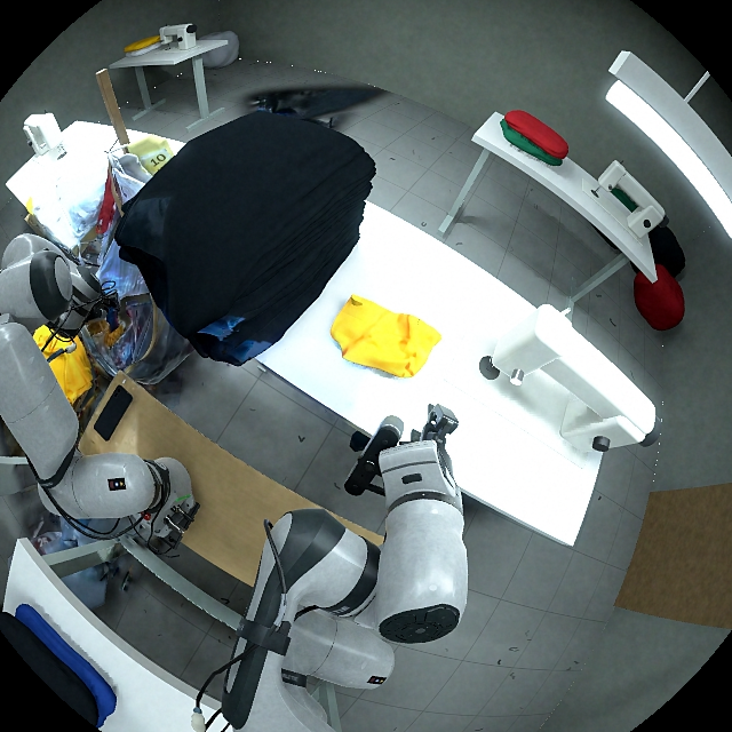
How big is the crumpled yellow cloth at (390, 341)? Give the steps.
Real size ≈ 21.1 cm
Edges: (334, 321), (428, 355)
Apparent size = √((428 - 334)² + (355 - 321)²) = 100 px
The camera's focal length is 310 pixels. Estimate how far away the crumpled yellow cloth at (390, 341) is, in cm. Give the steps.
Depth = focal length · real size / apparent size = 310 · 21.1 / 100 = 65.4 cm
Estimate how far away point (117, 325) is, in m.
0.779
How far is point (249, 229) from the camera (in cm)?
36.4
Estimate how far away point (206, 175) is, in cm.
34.8
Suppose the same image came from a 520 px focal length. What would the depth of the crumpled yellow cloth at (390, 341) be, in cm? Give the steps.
Depth = focal length · real size / apparent size = 520 · 21.1 / 100 = 109.7 cm
